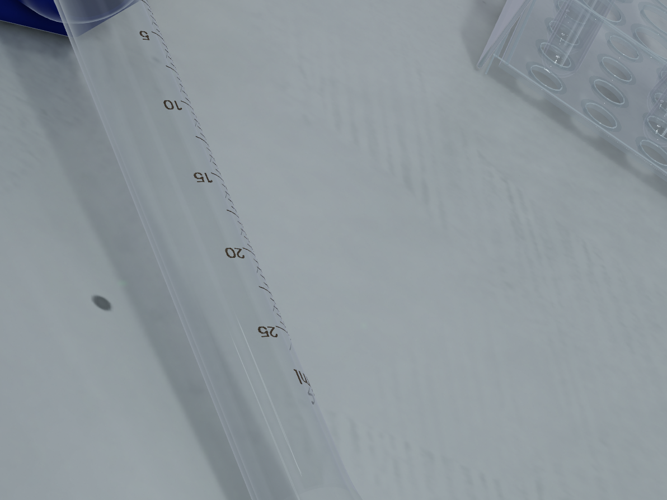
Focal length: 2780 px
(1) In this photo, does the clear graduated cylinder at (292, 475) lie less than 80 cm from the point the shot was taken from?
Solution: yes
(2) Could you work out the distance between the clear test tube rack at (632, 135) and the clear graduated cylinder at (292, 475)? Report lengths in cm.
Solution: 27.1 cm
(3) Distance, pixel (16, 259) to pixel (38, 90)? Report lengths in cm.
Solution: 6.9 cm
